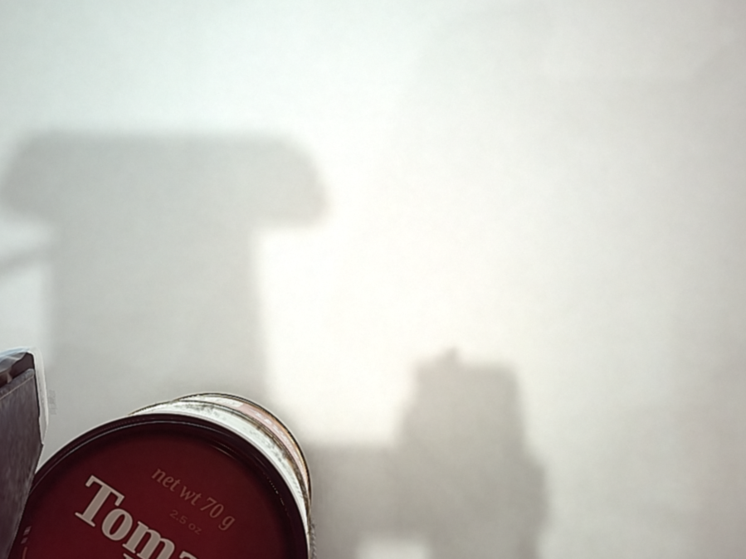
move to point <111, 521> in tool frame:
2.0 inches to the left; 1.6 inches down; 1.4 inches forward
TCP line-up move for point <131, 426>:
1.9 inches to the left; 1.0 inches down
hand lateral shift for point <201, 430>:
1.5 inches to the left
forward TCP travel left to point <201, 430>:
1.7 inches
gripper-frame up/down to point <201, 430>:
1.0 inches down
